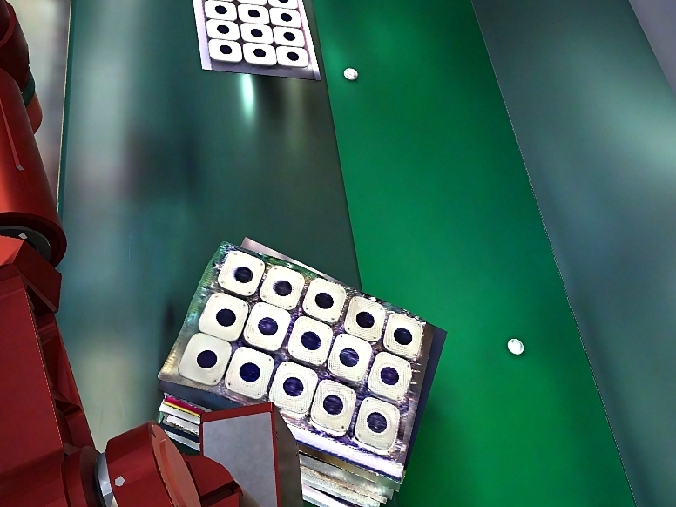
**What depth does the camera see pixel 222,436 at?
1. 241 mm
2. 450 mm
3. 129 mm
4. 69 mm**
2. 450 mm

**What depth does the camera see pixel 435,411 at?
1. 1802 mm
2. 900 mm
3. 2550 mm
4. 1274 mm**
2. 900 mm

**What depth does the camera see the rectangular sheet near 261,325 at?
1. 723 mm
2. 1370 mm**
1. 723 mm

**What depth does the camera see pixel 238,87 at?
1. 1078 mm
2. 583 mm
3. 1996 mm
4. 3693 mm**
1. 1078 mm

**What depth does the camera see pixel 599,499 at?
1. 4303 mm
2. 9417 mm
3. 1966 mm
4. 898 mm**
4. 898 mm

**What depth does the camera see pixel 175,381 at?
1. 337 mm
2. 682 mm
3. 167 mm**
2. 682 mm

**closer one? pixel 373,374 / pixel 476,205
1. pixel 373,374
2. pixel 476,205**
1. pixel 373,374

